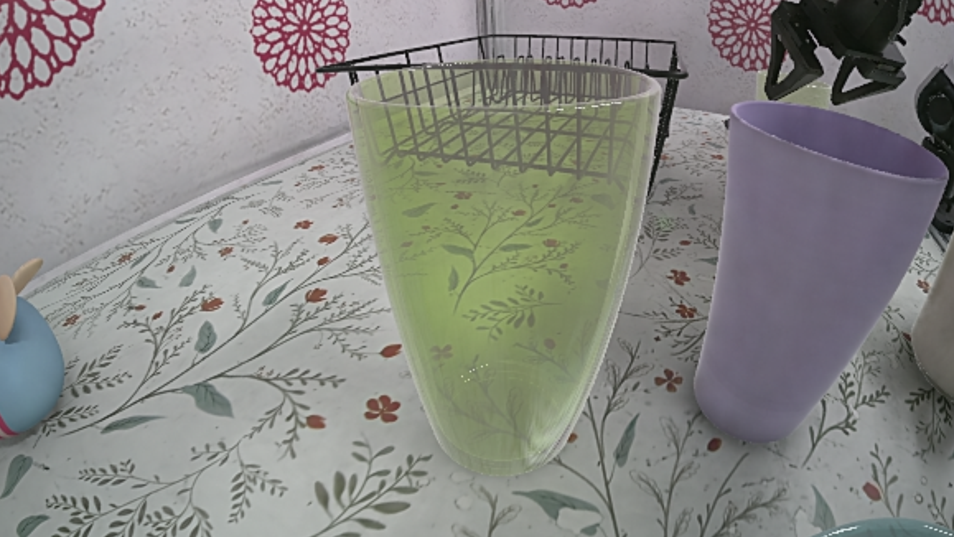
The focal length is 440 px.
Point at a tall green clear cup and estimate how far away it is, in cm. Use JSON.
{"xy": [551, 216], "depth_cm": 8.5}
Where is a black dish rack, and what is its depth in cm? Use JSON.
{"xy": [664, 127], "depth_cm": 31.3}
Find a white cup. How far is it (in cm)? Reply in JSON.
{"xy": [928, 320], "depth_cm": 12.9}
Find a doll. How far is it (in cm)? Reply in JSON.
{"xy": [18, 382], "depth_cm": 12.7}
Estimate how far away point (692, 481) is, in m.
0.129
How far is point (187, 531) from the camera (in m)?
0.117
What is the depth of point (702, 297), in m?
0.232
